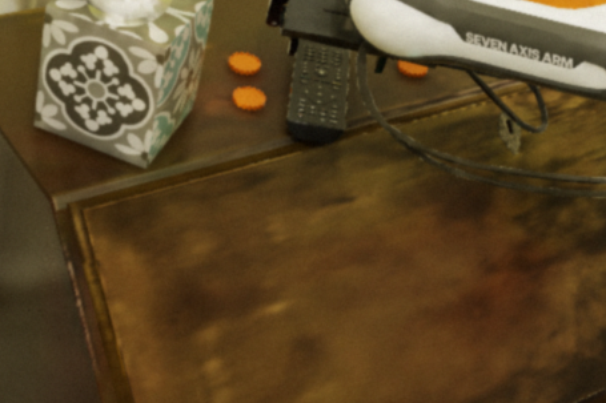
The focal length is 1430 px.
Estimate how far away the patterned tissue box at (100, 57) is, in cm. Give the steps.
Physical size ≈ 14.6 cm
Edges: (41, 46), (199, 77)
Size in pixels = √((199 - 41)² + (77 - 46)²) = 161 px
Depth = focal length · physical size / size in pixels = 1430 · 14.6 / 161 = 129.7 cm
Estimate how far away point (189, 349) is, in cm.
124.6
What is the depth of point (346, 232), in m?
1.36
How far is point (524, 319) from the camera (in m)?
1.47
